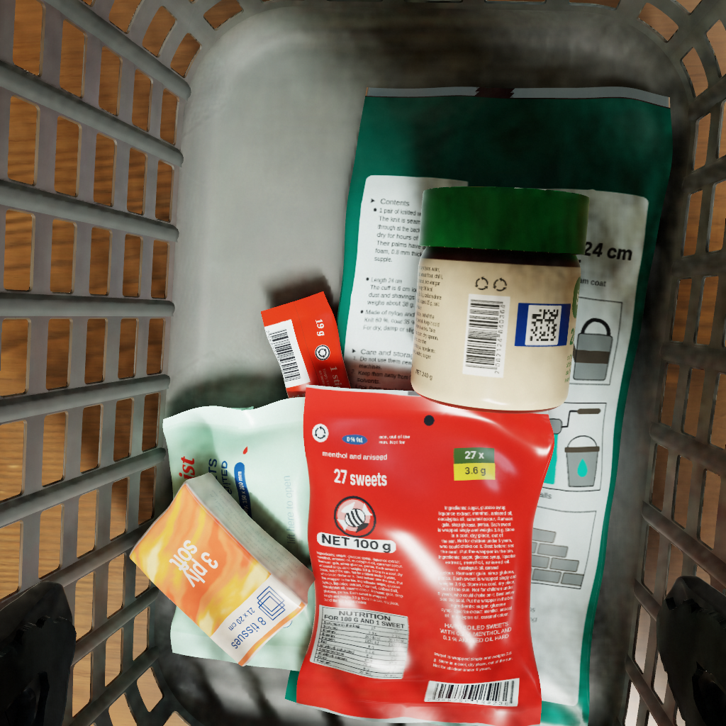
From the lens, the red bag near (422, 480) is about 11.8 in away.
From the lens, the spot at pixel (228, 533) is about 11.6 in away.
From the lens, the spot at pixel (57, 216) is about 9.8 in away.
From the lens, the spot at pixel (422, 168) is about 12.4 in away.
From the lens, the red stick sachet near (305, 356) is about 12.7 in away.
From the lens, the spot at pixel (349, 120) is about 13.0 in away.
